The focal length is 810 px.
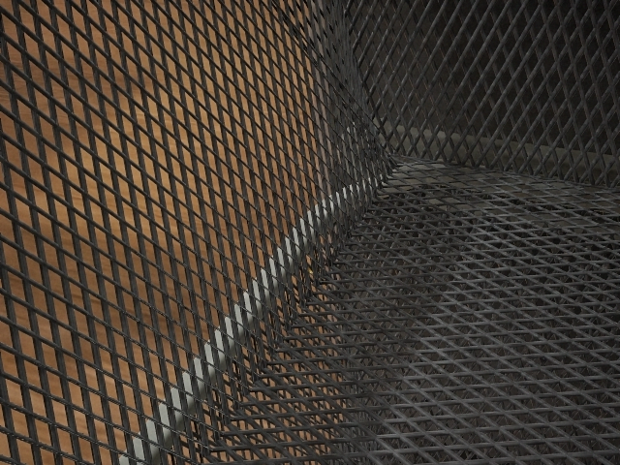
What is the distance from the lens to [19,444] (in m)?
0.59

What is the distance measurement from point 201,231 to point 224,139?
58.7 centimetres

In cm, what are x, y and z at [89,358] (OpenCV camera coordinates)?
(-18.0, 10.3, 65.9)

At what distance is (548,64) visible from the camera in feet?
1.06

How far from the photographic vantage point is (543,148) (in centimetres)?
34.1

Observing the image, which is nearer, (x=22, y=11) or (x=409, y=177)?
(x=409, y=177)

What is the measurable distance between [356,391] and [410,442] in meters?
0.20

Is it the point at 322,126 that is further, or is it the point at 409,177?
the point at 409,177

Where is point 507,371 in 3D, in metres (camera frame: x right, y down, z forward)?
(0.052, 0.037, 0.214)

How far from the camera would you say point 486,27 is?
1.068 ft

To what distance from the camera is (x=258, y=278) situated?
223 millimetres

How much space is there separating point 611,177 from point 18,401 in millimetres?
483

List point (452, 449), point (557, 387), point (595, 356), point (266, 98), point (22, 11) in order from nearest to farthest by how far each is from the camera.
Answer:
point (452, 449) → point (595, 356) → point (266, 98) → point (557, 387) → point (22, 11)

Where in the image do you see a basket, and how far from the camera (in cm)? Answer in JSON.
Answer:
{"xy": [359, 85], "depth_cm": 29.1}

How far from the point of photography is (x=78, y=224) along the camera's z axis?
823 millimetres

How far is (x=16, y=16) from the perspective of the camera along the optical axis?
16.6 centimetres

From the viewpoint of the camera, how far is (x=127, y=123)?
3.282 feet

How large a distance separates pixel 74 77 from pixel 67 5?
1.00m
